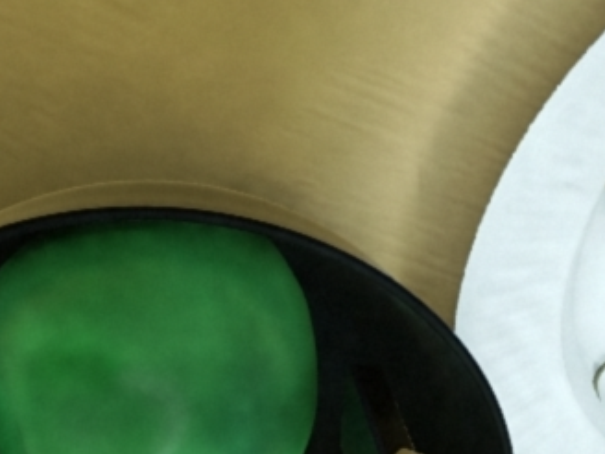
is the camera less than 19cm away from the spot at (48, 347)
(a) No (b) Yes
-> b
From where this photo was taken, how far away is the spot at (511, 351)?
(a) 105cm (b) 221cm (c) 50cm (d) 24cm
-> d
The spot at (312, 157) vs the green fruit at pixel (122, 334): is the first one nearer the camera?
(a) No (b) Yes
-> a
Would the spot at (449, 275) be more than 46cm from the camera in this shot?
(a) Yes (b) No
-> b
Need to know if the spot at (146, 34) is further from the camera than the spot at (43, 423).
(a) No (b) Yes
-> b
Where along the depth axis is the spot at (476, 279), counting from the camera?
(a) 22cm (b) 47cm
-> a
